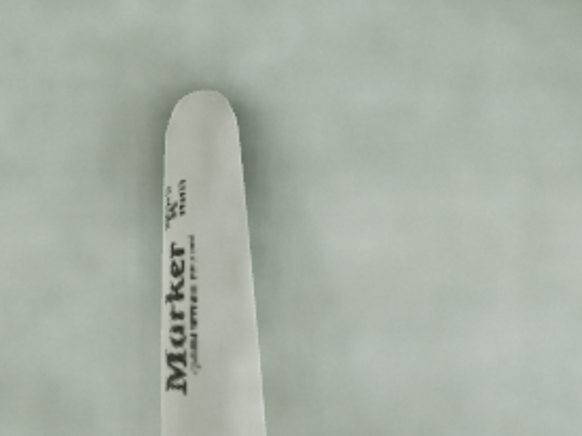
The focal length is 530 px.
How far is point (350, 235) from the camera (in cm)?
13.1
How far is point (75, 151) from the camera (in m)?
0.130
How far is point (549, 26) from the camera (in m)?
0.133
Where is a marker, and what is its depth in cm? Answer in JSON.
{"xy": [212, 320], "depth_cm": 8.9}
